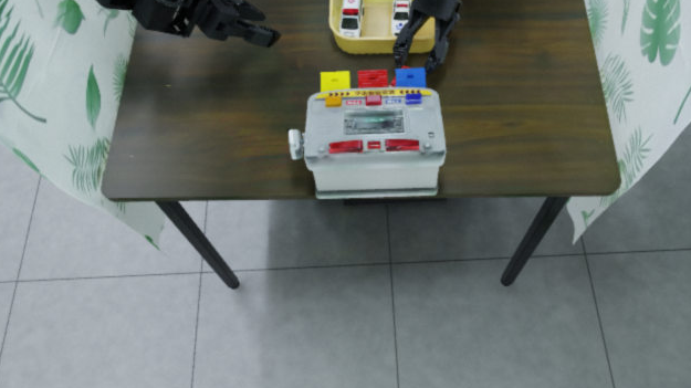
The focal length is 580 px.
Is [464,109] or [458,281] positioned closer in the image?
[464,109]

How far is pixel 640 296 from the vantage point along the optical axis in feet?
5.671

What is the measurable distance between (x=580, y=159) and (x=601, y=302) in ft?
2.592

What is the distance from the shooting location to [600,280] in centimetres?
175.8

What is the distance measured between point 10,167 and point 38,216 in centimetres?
24.1

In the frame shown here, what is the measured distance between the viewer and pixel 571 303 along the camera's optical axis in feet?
5.688

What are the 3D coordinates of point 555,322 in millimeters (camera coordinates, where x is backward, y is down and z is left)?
(-1713, 377, -618)

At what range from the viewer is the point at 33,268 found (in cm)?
189.6

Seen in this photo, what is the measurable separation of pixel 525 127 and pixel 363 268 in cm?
82.0

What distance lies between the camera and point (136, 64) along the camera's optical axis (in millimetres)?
1285

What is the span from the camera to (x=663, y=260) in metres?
1.771

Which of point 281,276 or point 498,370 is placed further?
point 281,276

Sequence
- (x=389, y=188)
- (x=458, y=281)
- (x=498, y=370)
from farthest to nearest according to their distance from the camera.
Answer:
(x=458, y=281) → (x=498, y=370) → (x=389, y=188)

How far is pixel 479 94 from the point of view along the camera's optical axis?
1.194 metres

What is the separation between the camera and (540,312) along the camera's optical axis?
172.8cm

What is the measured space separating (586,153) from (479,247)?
0.750 m

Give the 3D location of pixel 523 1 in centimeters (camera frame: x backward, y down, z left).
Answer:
(-129.1, -42.7, -39.5)

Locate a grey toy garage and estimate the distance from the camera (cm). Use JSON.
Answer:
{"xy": [343, 123], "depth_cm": 100.7}
